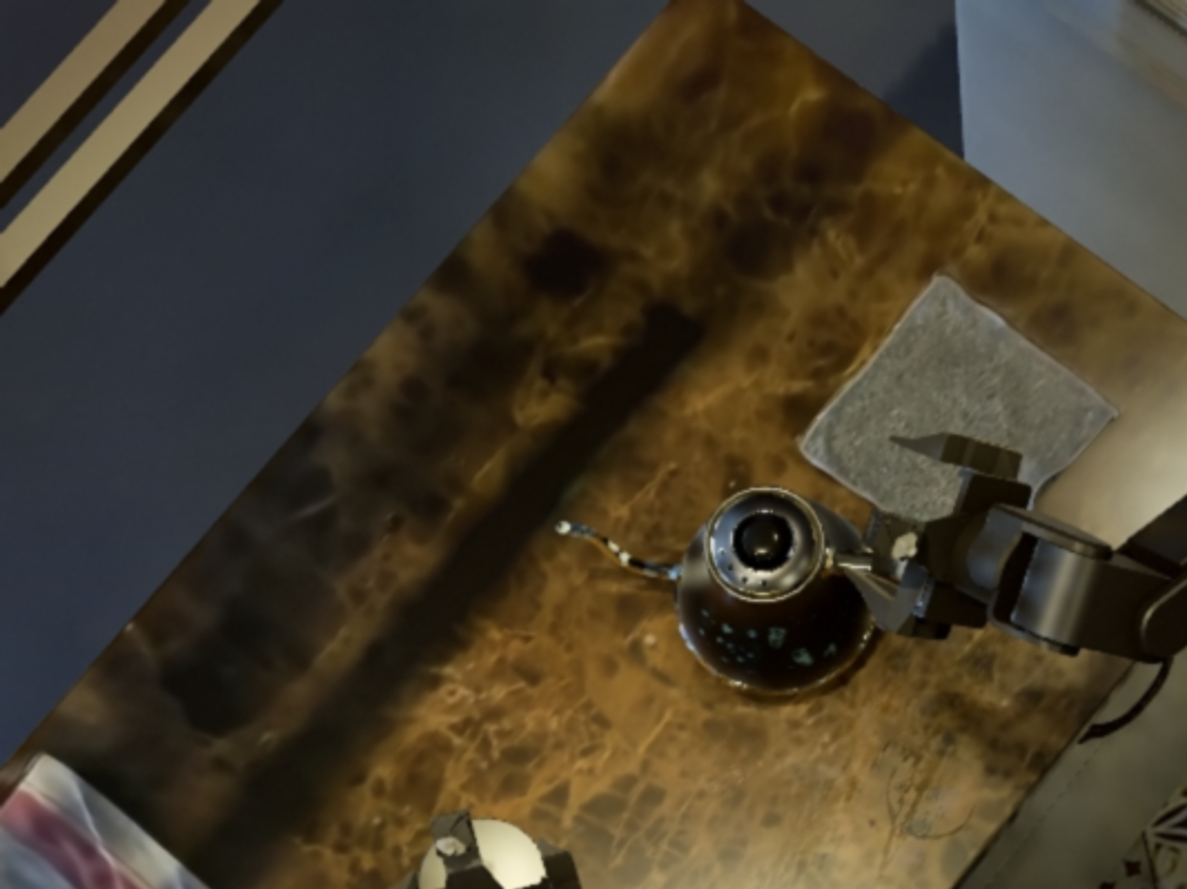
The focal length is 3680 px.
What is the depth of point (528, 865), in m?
2.55
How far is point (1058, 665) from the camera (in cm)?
285.4
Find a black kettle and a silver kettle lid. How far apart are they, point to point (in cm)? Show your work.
Black kettle: pixel (827, 631), depth ~ 278.6 cm
Silver kettle lid: pixel (785, 549), depth ~ 272.7 cm
Offset across the image ~ 7.2 cm
Depth offset = 278.6 - 272.7 = 5.9 cm
Straight-line distance = sqrt(offset across the image**2 + depth offset**2) = sqrt(7.2**2 + 5.9**2) = 9.3 cm
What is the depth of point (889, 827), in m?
2.83
